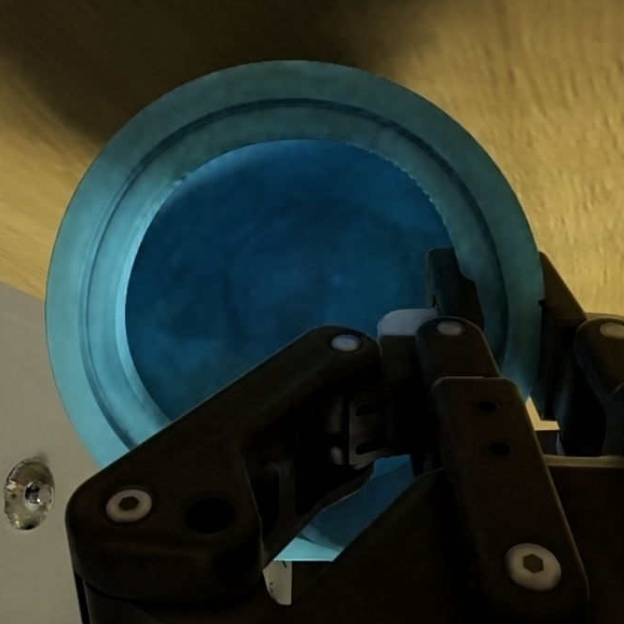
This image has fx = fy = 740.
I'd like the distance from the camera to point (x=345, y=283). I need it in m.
Point (x=345, y=283) sits about 0.221 meters away.
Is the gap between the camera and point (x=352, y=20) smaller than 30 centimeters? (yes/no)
yes
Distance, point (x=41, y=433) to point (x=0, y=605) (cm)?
Just about 18.8 centimeters.
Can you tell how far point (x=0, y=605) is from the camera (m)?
Approximately 0.792 meters.
